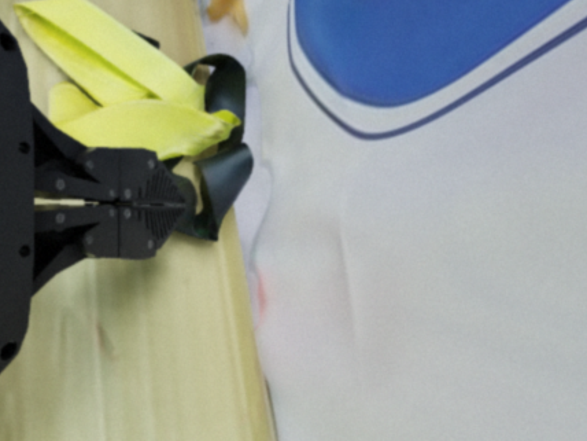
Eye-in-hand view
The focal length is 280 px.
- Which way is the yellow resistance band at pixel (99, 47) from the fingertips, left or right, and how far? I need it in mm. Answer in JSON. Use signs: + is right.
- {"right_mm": -70}
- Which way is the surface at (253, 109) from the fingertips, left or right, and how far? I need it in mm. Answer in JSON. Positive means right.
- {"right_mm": 46}
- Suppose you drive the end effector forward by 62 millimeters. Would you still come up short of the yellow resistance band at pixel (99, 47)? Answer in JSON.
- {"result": false}
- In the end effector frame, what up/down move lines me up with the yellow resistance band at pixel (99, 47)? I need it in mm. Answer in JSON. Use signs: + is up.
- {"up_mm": 131}
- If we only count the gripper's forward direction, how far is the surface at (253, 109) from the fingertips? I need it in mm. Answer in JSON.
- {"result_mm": 119}
